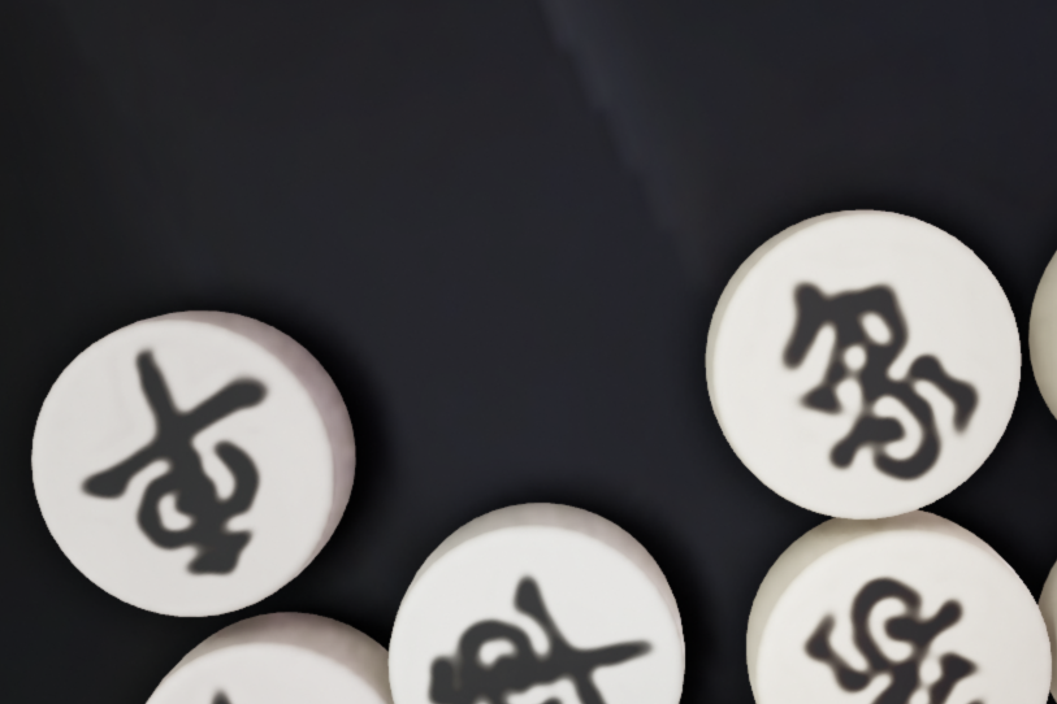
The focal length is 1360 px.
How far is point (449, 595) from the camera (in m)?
0.12
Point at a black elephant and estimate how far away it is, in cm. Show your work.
Pixel: (919, 618)
Endpoints: (748, 676), (1050, 646)
Apparent size = sqrt((1050 - 748)^2 + (676 - 646)^2) = 303 px
Actual size: about 2.7 cm
Depth = focal length * actual size / apparent size = 1360 * 2.7 / 303 = 12.1 cm
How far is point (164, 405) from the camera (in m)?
0.12
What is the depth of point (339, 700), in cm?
12.0
